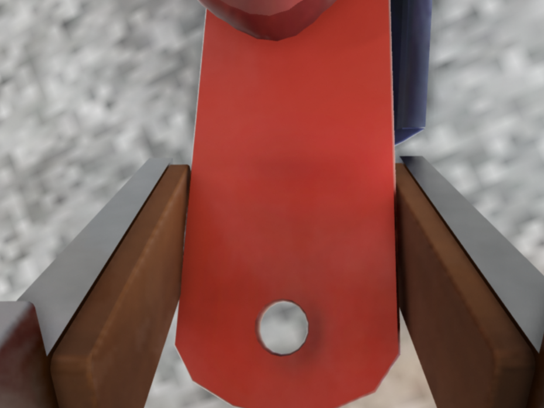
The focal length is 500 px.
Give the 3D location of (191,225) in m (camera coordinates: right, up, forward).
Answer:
(-0.012, -0.003, 0.075)

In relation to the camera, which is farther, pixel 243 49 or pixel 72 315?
pixel 243 49

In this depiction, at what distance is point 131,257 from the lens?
52 mm

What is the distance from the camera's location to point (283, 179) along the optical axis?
0.240ft

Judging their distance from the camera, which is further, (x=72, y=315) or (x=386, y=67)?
(x=386, y=67)

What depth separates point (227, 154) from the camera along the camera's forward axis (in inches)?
3.02

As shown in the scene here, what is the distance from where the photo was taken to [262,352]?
67mm

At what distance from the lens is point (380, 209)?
0.224 feet

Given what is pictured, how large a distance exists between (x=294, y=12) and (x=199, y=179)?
29 mm

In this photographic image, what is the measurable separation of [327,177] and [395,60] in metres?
0.040

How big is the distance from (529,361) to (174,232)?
0.150ft

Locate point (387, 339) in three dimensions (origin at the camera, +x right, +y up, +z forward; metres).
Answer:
(0.015, -0.017, 0.063)

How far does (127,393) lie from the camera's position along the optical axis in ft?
0.155

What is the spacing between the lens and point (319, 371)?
0.064 m

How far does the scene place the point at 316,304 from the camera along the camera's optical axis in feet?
0.220

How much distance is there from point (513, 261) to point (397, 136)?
0.053m

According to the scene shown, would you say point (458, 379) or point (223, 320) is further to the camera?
point (223, 320)

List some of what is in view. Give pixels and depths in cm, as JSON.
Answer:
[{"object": "red plane iron", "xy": [298, 161], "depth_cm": 7.3}]
